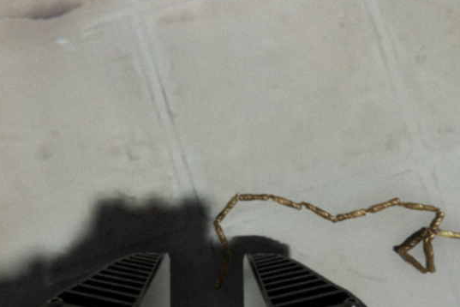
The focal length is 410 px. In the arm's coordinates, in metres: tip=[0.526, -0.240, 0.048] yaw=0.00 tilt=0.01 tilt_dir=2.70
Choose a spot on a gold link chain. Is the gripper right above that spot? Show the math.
Gold link chain: at (452, 235)
Going straight down, the gripper lands at: (208, 255)
Gap right in the image: about 0.096 m
Gap up in the image: about 0.009 m
Image right, in the arm's axes = (cos(yaw), sin(yaw)) = (cos(0.00), sin(0.00)) = (1.000, 0.000)
Image up, in the arm's axes = (-sin(yaw), cos(yaw)) = (0.000, 1.000)
Move = gap right * image right + gap up * image up = 0.096 * (1.000, 0.000) + 0.009 * (0.000, 1.000) = (0.096, 0.009) m
Goal = tip + move = (0.526, -0.240) + (0.096, 0.009) = (0.622, -0.231) m
Distance to move = sqrt(0.096^2 + 0.009^2) = 0.096 m
Lined up (within 0.02 m)? 0.096 >= 0.02, so no
